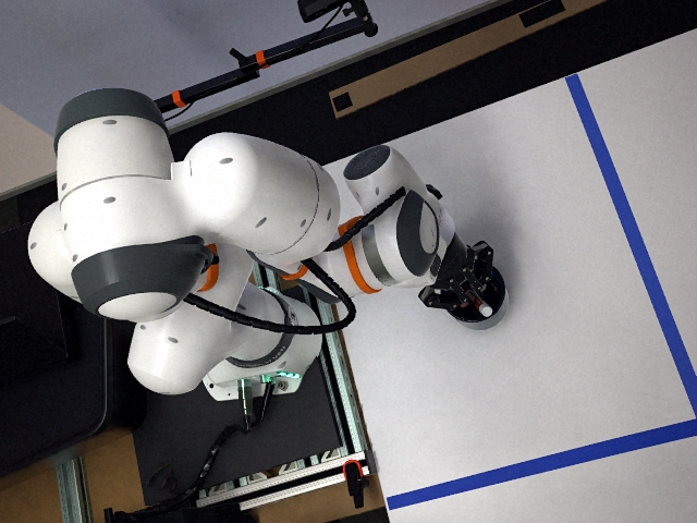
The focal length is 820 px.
[request] depth of the spot at pixel x=243, y=73
No need to be exact. Write numbers in words.
[reply] one hundred forty-one centimetres
[request] Please tell me the depth of the spot at pixel x=274, y=373 as seen from the camera. No need to be exact. Write numbers in words.
[reply] one hundred twenty-nine centimetres
[request] Which object lies further away from the lens, the spot at pixel x=351, y=128 or the spot at pixel x=679, y=78?
[reply] the spot at pixel x=351, y=128
[request] Does the spot at pixel x=291, y=447 lie beyond 80 centimetres of the camera?
[reply] yes
[request] Is the spot at pixel x=329, y=187 nearer to the point the photo was taken from than the spot at pixel x=74, y=362?
[reply] yes
[request] Length of the straight line joining the spot at pixel x=679, y=78 and the spot at pixel x=291, y=447? No need to be exact. Write numbers in words.
[reply] eighty-eight centimetres
